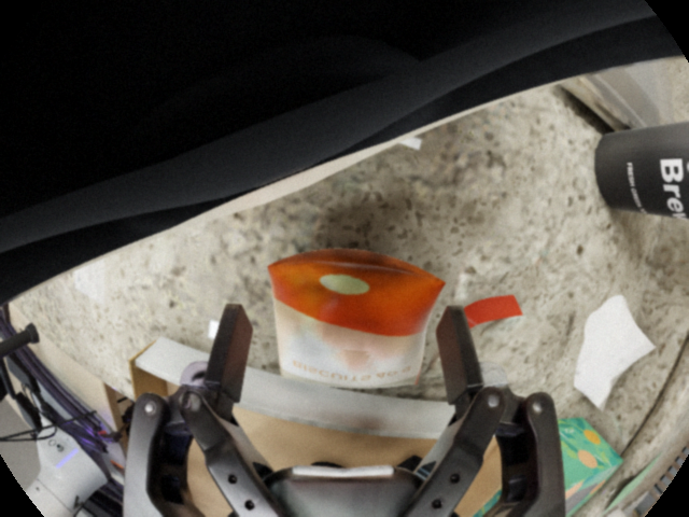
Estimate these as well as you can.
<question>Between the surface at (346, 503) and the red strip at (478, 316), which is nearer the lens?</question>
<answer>The surface at (346, 503)</answer>
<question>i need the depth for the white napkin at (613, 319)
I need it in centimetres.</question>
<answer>Approx. 17.3 cm</answer>
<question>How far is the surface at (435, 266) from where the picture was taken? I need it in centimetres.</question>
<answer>Approx. 16.8 cm</answer>
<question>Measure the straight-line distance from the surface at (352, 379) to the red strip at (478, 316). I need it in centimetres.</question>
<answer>Approx. 9.3 cm</answer>
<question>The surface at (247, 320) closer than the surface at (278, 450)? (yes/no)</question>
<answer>Yes</answer>
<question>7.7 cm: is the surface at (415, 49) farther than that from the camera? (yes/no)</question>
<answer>Yes</answer>
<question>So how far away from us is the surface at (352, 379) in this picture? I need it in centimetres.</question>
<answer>Approx. 14.1 cm</answer>
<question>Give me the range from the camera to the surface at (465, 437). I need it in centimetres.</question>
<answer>Approx. 6.4 cm</answer>
